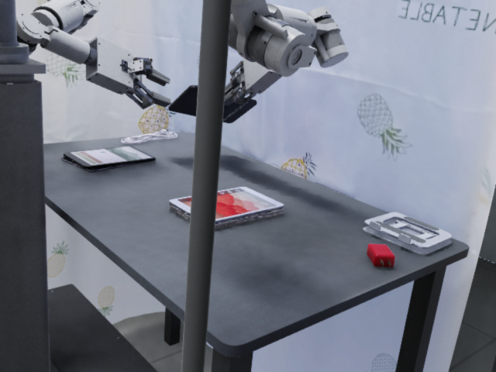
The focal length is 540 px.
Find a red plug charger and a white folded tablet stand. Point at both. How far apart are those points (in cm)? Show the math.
Red plug charger: at (378, 254), depth ≈ 90.5 cm
White folded tablet stand: at (415, 238), depth ≈ 100.5 cm
Gap in the image plane ≈ 9.5 cm
Depth gap = 100.5 - 90.5 = 10.0 cm
Distance = sqrt(gap in the image plane^2 + depth gap^2) = sqrt(9.5^2 + 10.0^2) = 13.8 cm
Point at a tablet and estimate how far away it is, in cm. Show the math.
Location: (117, 157)
Edges: (71, 161), (146, 153)
Apparent span = sqrt((146 - 71)^2 + (161 - 153)^2) = 75 px
Real span ≈ 19.3 cm
Distance from the camera = focal length * real span / apparent span = 540 * 19.3 / 75 = 139.0 cm
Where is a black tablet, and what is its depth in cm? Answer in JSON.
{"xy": [125, 165], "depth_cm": 132.3}
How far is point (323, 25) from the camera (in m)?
1.018
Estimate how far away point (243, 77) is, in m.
1.251
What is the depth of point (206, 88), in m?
0.422
